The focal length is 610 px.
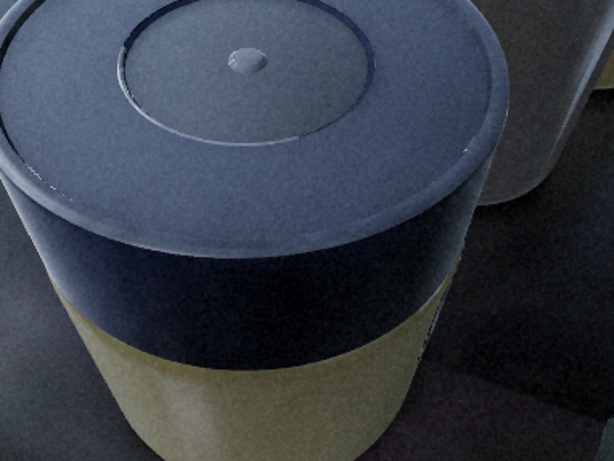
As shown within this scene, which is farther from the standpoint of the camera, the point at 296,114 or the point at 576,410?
the point at 576,410

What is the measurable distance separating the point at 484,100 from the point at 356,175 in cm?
2.7

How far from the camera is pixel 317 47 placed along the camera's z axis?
11.0 centimetres

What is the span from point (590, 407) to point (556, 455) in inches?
0.79

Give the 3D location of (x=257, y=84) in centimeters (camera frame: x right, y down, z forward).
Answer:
(-0.8, -2.4, 10.3)

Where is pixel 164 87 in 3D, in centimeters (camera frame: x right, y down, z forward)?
(-2.3, -2.3, 10.2)

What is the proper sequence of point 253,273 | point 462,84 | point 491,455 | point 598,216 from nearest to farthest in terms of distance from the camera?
1. point 253,273
2. point 462,84
3. point 491,455
4. point 598,216

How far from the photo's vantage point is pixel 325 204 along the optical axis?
85 mm

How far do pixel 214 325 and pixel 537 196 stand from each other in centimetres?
17.5

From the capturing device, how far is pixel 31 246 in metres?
0.21

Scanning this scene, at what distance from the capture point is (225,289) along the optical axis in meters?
0.08

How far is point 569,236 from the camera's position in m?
0.22

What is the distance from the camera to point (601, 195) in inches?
9.16

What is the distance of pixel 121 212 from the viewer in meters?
0.08

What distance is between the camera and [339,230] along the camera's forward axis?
0.08m

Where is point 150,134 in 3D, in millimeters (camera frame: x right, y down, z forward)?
(-24, -14, 93)

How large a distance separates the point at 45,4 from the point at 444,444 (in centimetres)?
14.4

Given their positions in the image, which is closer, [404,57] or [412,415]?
[404,57]

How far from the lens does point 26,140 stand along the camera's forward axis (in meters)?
0.09

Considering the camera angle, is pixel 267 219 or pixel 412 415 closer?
pixel 267 219

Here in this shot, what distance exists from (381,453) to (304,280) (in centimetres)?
10.3

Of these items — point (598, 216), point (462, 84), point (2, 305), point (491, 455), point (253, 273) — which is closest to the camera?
point (253, 273)
